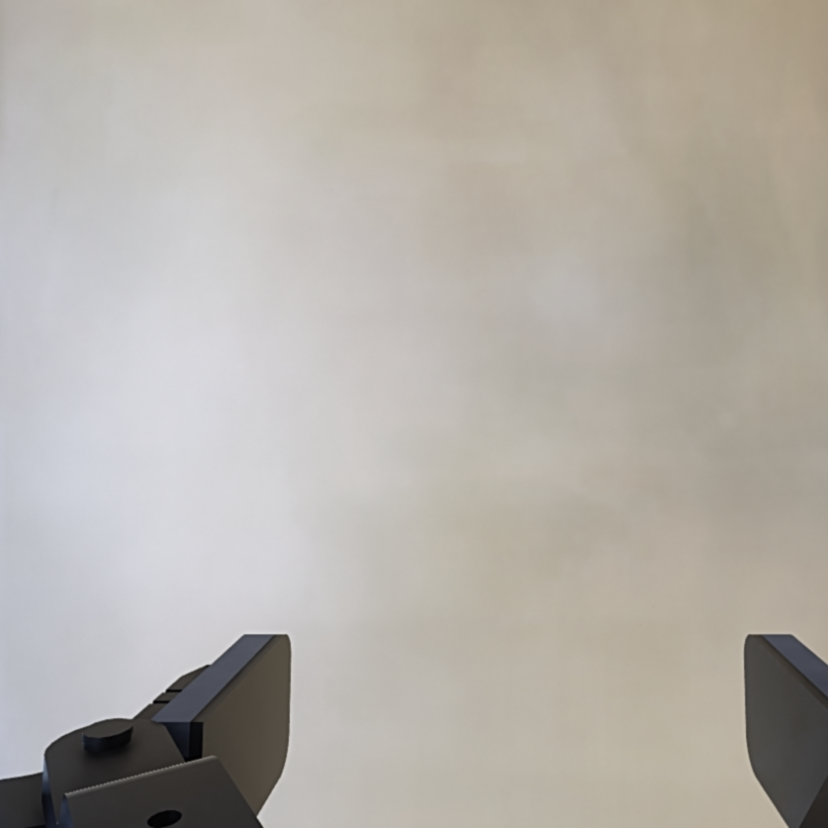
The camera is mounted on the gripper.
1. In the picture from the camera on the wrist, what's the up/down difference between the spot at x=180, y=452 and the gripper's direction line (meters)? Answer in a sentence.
Relative to where the jaws point in the wrist view, the spot at x=180, y=452 is 0.022 m up.
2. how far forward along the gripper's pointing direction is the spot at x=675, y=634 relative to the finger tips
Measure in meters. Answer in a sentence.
Depth-wise, along the approach, the spot at x=675, y=634 lies in front of the fingers by 0.223 m.
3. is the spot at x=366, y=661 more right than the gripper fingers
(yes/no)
No
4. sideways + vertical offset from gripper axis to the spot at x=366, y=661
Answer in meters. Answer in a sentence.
To center the spot at x=366, y=661 on the tool axis, the gripper moves 0.065 m left and 0.071 m down.
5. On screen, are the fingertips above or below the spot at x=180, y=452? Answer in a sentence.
In the camera image, the fingertips are below the spot at x=180, y=452.
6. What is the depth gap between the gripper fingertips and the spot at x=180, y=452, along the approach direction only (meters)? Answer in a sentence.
Projected onto the approach axis, the distance from the fingertips to the spot at x=180, y=452 comes to 0.223 m.
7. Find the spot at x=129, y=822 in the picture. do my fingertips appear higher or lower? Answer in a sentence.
The fingertips are higher in the picture.
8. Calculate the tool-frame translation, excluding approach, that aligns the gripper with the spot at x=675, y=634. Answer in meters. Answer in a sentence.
The alignment correction needed for the spot at x=675, y=634 in gripper coordinates is 0.074 m right and 0.059 m down.
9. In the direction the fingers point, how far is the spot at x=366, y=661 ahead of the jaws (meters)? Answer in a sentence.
Only counting the approach direction, the spot at x=366, y=661 is forward of the fingertip plane by 0.224 m.
